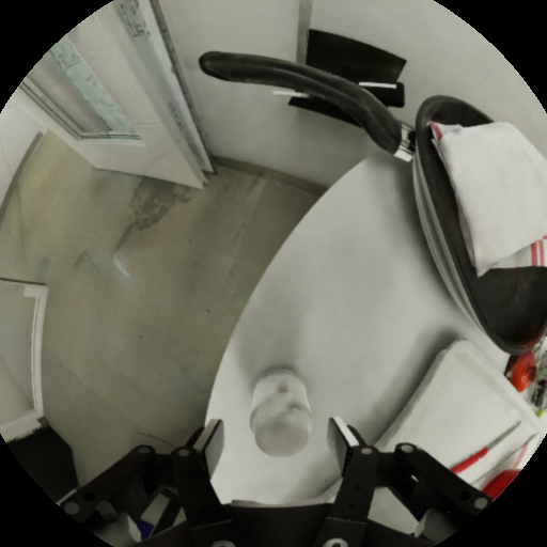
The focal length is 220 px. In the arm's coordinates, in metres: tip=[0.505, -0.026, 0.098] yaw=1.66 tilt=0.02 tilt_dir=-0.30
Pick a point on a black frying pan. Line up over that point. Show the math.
Black frying pan: at (493, 297)
Where the gripper would land: (275, 397)
Gap right in the image ≈ 0.259 m
Gap up in the image ≈ 0.073 m
Image right, in the arm's axes = (cos(yaw), sin(yaw)) = (cos(1.66), sin(1.66)) = (-0.089, 0.996)
Image up, in the arm's axes = (-sin(yaw), cos(yaw)) = (-0.996, -0.089)
Move = gap right × image right + gap up × image up = 0.259 × (-0.089, 0.996) + 0.073 × (-0.996, -0.089) = (-0.096, 0.251) m
Target = tip + move = (0.505, -0.026) + (-0.096, 0.251) = (0.409, 0.225) m
Distance to move = √((-0.096)² + 0.251²) = 0.269 m
Already lined up (within 0.02 m)? 0.269 ≥ 0.02, so no
